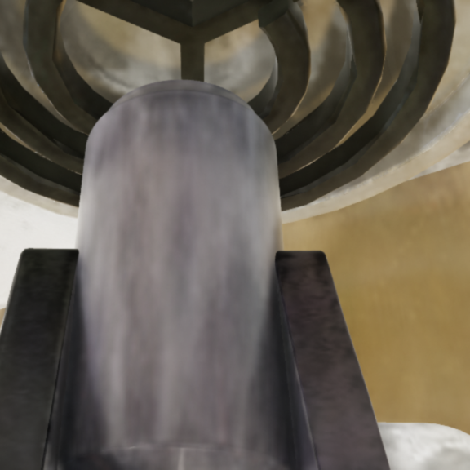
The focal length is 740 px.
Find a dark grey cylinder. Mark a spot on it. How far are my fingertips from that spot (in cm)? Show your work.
Where the fingertips would meet: pixel (176, 291), depth: about 9.9 cm
Dark grey cylinder: pixel (188, 277), depth: about 8.1 cm
Forward = object depth - fingertip depth = 8.1 - 9.9 = -1.8 cm
Right of the fingertips: about 0.1 cm
Down from the fingertips: about -0.3 cm
Total distance = sqrt(forward^2 + right^2 + down^2) = sqrt((-1.8)^2 + 0.1^2 + (-0.3)^2) = 1.8 cm
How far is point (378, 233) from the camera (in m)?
0.177
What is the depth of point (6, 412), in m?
0.071
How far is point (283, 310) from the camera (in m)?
0.083
